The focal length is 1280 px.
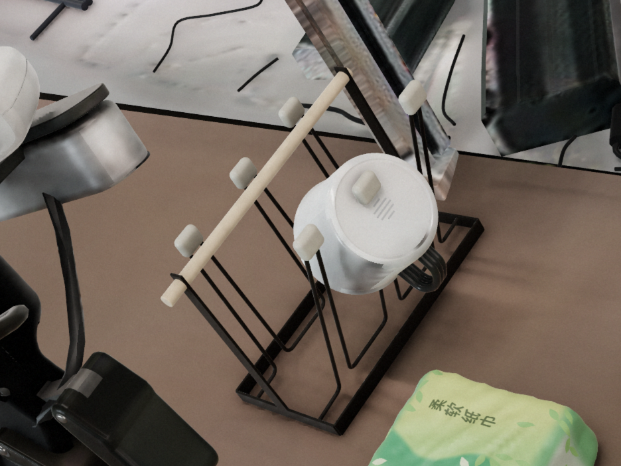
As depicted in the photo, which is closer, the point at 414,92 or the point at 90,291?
the point at 414,92

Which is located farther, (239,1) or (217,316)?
(239,1)

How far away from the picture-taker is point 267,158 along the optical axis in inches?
52.91

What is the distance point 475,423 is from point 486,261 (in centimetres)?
22.4

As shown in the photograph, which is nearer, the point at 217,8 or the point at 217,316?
the point at 217,316

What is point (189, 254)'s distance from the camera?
39.56 inches

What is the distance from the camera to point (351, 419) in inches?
40.34

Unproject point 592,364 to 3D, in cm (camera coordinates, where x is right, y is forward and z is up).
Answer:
(20.8, 94.8, -9.7)

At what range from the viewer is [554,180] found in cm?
109.3

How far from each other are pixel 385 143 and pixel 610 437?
12.98 inches

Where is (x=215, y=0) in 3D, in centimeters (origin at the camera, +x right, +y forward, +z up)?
(-12.3, 166.7, 30.2)

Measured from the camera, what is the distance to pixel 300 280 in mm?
1184

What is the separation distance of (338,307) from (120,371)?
69.9cm

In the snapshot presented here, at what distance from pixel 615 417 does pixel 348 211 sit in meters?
0.239

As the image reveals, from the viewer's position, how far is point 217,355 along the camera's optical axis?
116.6 centimetres

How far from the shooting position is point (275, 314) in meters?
1.167

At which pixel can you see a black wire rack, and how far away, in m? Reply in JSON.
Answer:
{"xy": [247, 168], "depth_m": 1.033}

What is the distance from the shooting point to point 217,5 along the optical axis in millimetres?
1654
